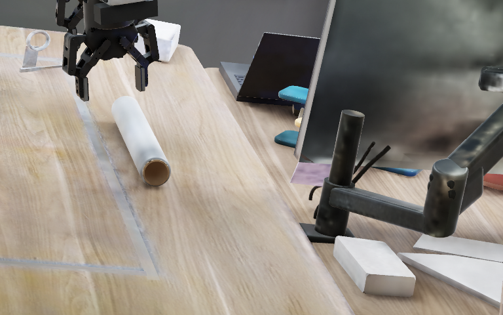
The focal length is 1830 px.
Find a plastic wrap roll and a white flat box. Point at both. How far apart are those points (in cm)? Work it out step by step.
Plastic wrap roll: at (154, 168), depth ≈ 279.7 cm
White flat box: at (371, 273), depth ≈ 254.8 cm
Difference across the image ≈ 34.5 cm
Depth difference = 279.7 - 254.8 = 24.9 cm
Total distance = sqrt(difference across the image^2 + depth difference^2) = sqrt(34.5^2 + 24.9^2) = 42.5 cm
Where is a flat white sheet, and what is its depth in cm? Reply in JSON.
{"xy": [486, 275], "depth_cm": 267.8}
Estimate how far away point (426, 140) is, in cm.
282.5
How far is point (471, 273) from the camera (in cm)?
267.6
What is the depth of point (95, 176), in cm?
275.0
